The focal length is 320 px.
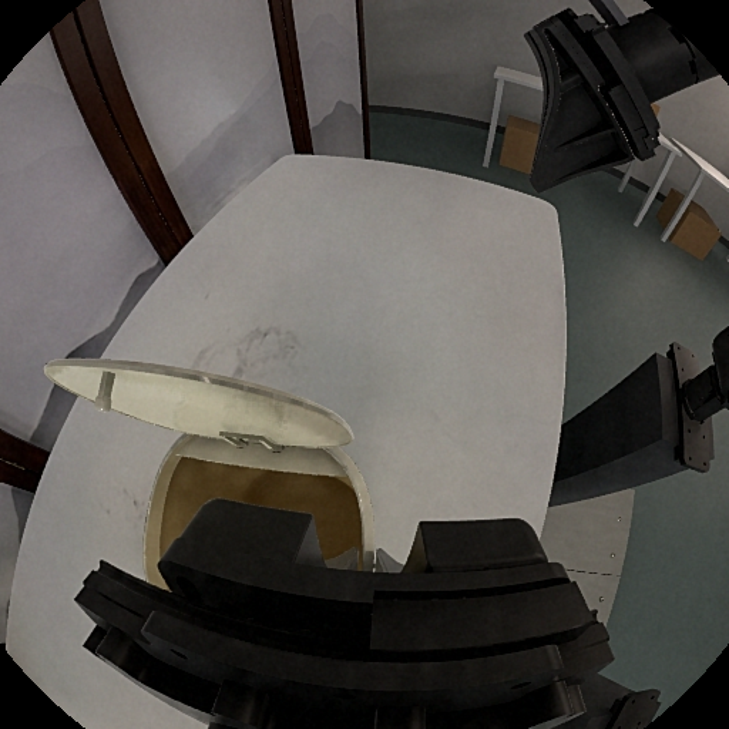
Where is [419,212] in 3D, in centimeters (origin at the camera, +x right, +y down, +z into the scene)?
(9.0, -24.9, 47.3)

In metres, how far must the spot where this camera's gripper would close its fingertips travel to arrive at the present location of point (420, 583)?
0.125

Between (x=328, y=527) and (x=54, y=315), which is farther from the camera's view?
(x=54, y=315)

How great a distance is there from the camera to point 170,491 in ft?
0.548

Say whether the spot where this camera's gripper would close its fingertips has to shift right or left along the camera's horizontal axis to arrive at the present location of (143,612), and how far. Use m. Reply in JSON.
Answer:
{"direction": "left", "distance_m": 0.032}

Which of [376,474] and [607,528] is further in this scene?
[607,528]

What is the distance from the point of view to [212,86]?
404mm

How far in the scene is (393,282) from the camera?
397mm

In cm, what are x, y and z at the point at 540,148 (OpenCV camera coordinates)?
(11.7, -14.4, 15.4)

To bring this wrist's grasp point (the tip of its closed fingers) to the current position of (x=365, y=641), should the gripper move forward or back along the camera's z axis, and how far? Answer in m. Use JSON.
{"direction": "back", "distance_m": 0.109}

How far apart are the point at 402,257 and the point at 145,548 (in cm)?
42.6

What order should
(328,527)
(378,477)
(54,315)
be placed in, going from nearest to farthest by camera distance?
(328,527), (378,477), (54,315)

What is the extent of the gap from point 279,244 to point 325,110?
0.722m

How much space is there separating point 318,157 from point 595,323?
137.6cm

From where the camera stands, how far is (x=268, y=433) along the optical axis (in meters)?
0.145

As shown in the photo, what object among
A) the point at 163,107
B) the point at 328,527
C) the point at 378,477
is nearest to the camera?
the point at 328,527

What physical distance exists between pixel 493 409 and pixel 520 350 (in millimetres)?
86

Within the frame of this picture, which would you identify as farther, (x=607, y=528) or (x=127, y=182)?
(x=607, y=528)

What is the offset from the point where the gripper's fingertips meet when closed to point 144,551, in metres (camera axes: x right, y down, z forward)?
(-0.127, 0.012, -0.011)

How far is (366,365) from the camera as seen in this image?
1.118 feet

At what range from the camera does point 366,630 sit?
35 millimetres

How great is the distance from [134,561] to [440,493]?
34.0cm

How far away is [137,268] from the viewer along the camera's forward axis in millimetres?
457

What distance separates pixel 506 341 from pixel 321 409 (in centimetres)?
32.9

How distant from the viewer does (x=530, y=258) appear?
0.417 metres

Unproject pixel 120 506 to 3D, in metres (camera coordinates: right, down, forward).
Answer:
(-0.284, 0.165, 0.265)

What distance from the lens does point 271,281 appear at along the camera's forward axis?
41.0cm
